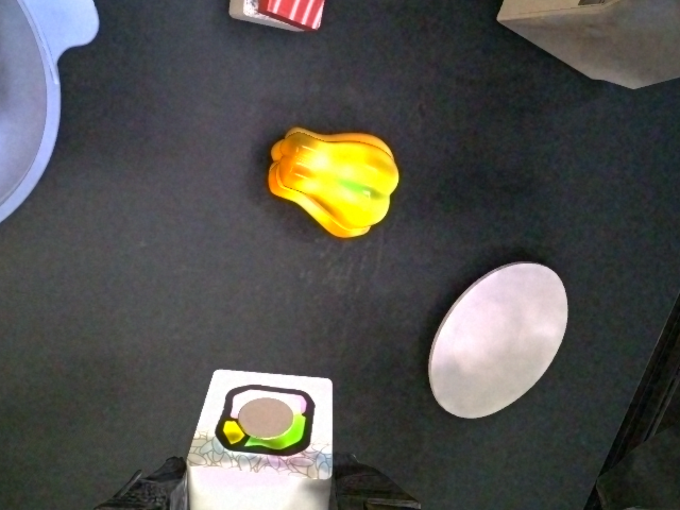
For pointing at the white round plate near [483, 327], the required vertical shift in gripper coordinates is down.
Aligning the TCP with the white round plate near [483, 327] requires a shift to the right.
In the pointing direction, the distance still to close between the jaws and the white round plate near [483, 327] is 21.5 cm.
